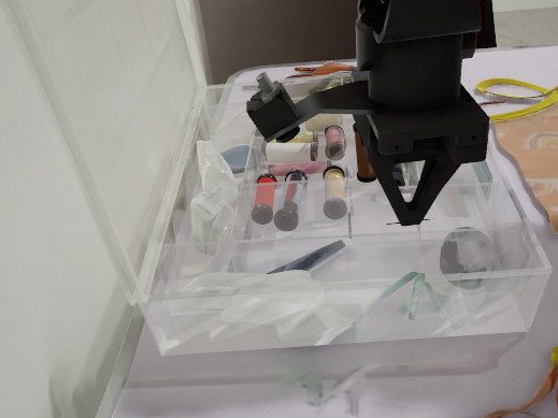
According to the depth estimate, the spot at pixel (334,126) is 24 inches from the camera.
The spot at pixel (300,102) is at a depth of 16 inches.
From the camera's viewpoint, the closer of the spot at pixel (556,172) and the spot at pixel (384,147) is the spot at pixel (384,147).
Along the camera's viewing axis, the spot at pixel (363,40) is 14 inches out.
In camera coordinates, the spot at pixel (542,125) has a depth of 24 inches.
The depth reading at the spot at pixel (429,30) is 13 inches.
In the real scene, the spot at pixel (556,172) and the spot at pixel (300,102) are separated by 10 inches, point to point.
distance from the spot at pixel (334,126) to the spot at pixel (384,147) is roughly 11 inches
